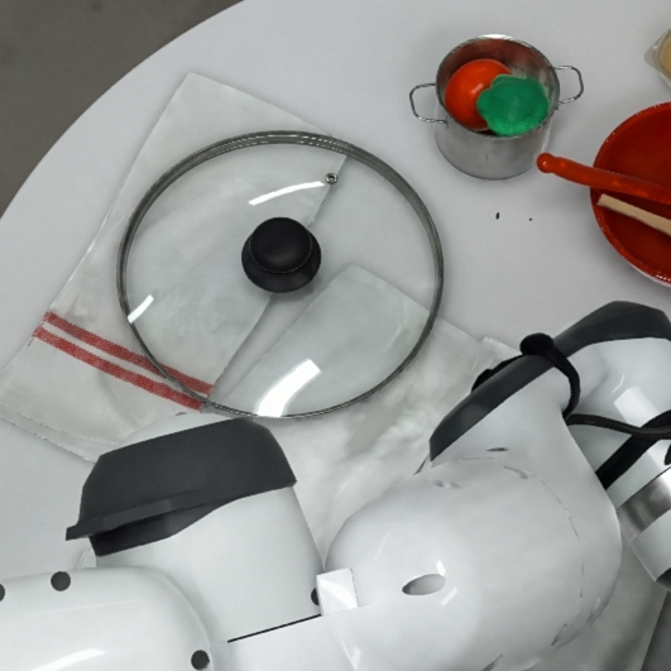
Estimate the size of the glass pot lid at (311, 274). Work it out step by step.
Actual span ~ 24.5 cm
Edge pixels: (116, 274), (443, 274)
Span in the image = 443 - 116 = 327 px
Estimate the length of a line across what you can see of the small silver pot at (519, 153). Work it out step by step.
Actual span ~ 11.0 cm
Edge pixels: (449, 163), (528, 44)
Span in the image = sqrt((528 - 449)**2 + (163 - 44)**2) = 143 px
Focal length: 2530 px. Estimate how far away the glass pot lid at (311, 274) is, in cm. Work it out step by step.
Depth = focal length * actual span / span in the image = 2530 * 24.5 / 327 = 189.6 cm
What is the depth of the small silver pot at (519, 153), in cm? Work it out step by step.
Depth = focal length * actual span / span in the image = 2530 * 11.0 / 143 = 194.6 cm
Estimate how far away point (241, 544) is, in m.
1.19
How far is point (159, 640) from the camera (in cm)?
110.9
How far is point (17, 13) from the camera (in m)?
2.91
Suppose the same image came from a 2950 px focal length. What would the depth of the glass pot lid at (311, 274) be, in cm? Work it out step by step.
Depth = focal length * actual span / span in the image = 2950 * 24.5 / 327 = 221.0 cm
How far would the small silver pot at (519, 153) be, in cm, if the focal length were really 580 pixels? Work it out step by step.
Depth = focal length * actual span / span in the image = 580 * 11.0 / 143 = 44.6 cm
